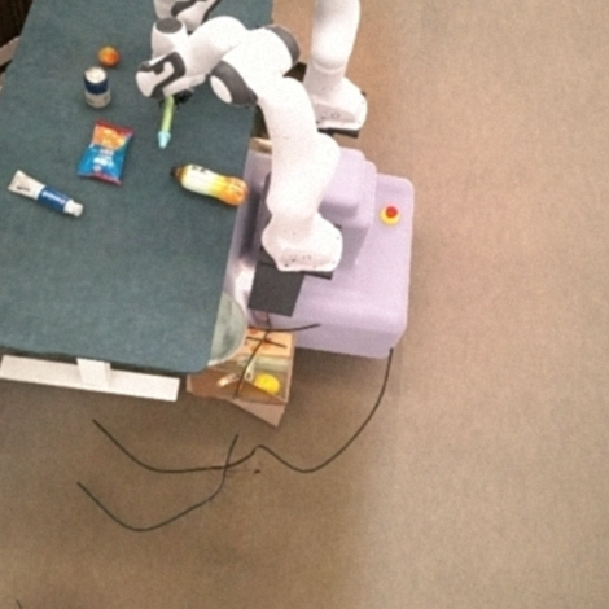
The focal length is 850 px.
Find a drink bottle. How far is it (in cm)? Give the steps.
Pixel: (233, 187)
Edges: (177, 172), (244, 194)
Size in pixels = √((244 − 177)² + (194 − 172)²) = 71 px
Real size ≈ 19.9 cm
Distance from the camera = focal length × real size ÷ size in pixels = 850 × 19.9 ÷ 71 = 238.2 cm
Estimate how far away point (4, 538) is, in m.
2.517
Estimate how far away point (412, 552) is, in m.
2.763
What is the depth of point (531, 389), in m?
3.145
